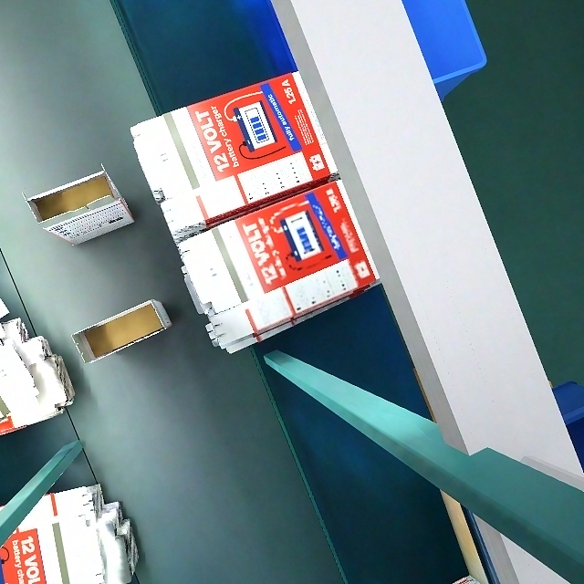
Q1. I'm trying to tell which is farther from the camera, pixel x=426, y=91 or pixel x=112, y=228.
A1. Pixel x=112, y=228

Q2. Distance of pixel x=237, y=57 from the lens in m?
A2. 1.46 metres

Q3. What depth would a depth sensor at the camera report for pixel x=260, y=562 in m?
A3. 1.42 metres

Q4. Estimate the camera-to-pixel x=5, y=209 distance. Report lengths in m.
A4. 1.34 metres

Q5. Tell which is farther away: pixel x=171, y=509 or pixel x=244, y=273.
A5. Pixel x=171, y=509

